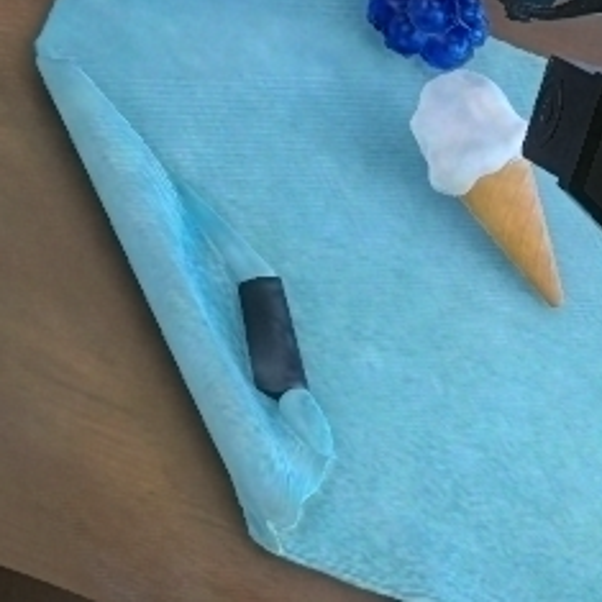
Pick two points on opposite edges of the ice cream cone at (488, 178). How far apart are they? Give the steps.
Physical size ≈ 7.9 cm
Endpoints: (449, 72), (524, 276)
Apparent size = √((524 - 449)² + (276 - 72)²) = 217 px
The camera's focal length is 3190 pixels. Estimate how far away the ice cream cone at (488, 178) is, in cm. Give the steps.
Distance from the camera = focal length × physical size / apparent size = 3190 × 7.9 / 217 = 116.1 cm
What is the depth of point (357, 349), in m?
1.099
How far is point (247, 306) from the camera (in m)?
1.077
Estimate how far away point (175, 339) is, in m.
1.052
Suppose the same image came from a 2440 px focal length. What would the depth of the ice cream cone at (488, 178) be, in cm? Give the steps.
Distance from the camera = focal length × physical size / apparent size = 2440 × 7.9 / 217 = 88.8 cm
